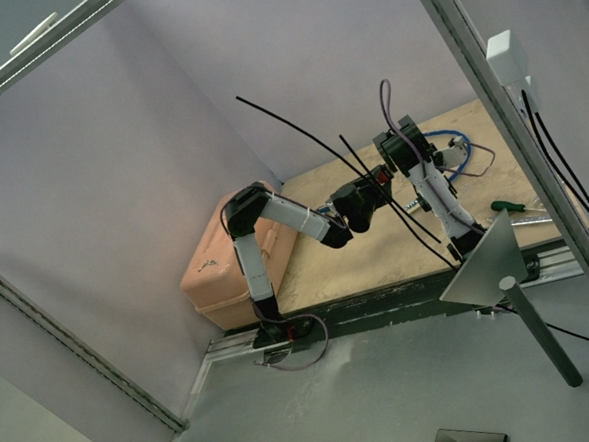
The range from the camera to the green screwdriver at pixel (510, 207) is 5.2ft.
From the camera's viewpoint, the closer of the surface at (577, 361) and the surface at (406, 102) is the surface at (577, 361).
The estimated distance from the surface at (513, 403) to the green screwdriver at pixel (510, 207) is 1.7ft.
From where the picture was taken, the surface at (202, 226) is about 7.0ft away.
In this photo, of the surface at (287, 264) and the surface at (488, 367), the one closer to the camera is the surface at (488, 367).
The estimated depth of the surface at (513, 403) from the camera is 4.0ft.
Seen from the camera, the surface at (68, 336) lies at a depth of 5.2ft.
